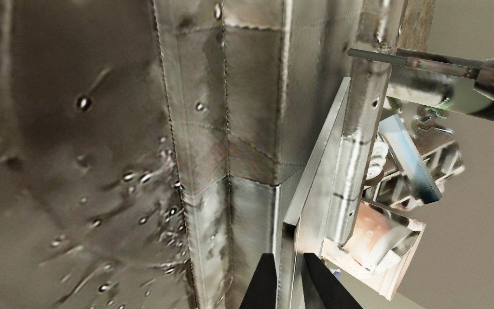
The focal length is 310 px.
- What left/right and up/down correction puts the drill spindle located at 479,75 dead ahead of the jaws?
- 78 mm right / 62 mm up
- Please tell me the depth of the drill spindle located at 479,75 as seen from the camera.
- 121 mm
